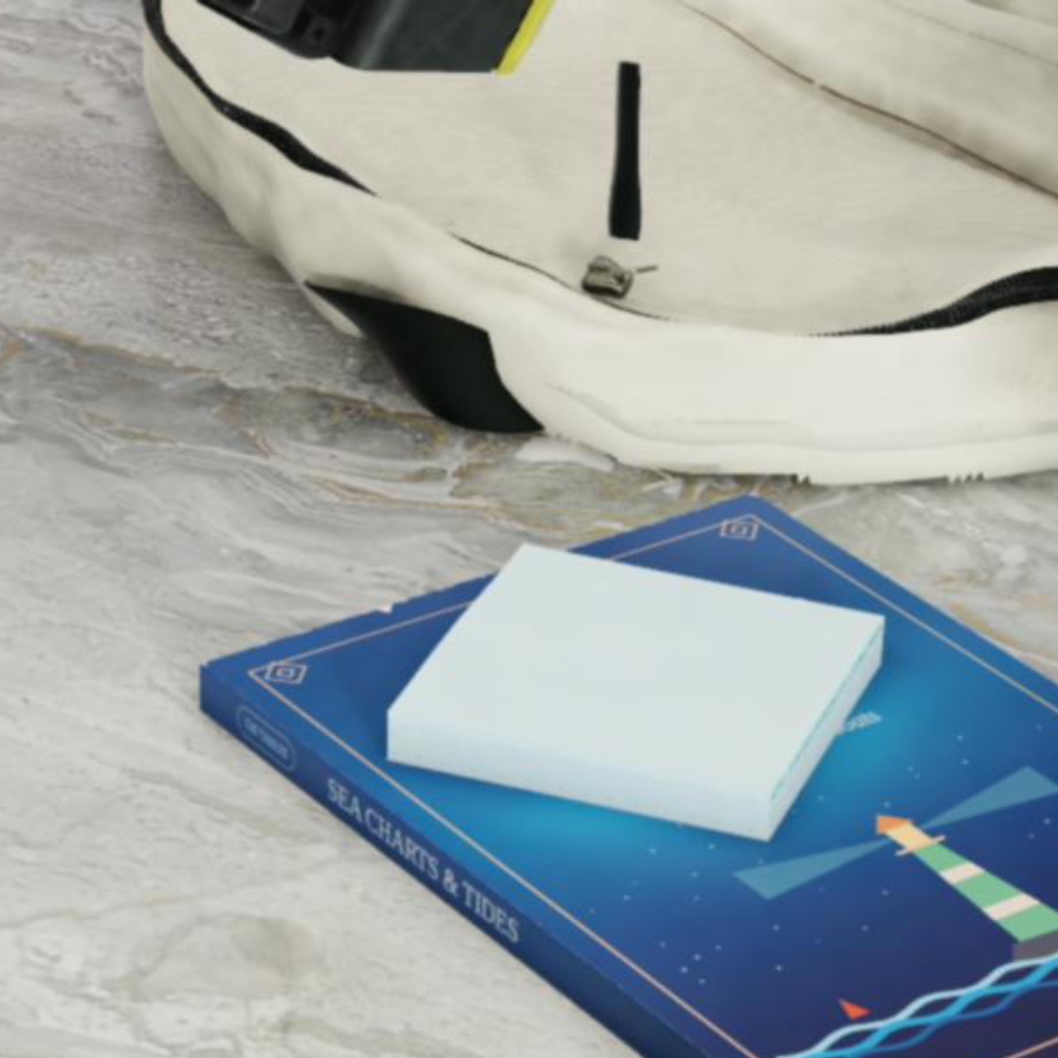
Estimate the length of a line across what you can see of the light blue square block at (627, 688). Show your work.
Physical span ≈ 8.0 cm
Edge pixels: (433, 649), (838, 731)
Span in pixels = √((838 - 433)² + (731 - 649)²) = 413 px
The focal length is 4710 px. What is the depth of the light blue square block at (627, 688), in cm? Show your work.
Distance from the camera = focal length · physical span / span in pixels = 4710 · 8.0 / 413 = 91.2 cm
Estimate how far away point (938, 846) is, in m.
0.881
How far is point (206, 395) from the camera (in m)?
1.057
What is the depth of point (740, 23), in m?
1.185
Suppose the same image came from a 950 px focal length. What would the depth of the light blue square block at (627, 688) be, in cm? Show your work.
Distance from the camera = focal length · physical span / span in pixels = 950 · 8.0 / 413 = 18.4 cm
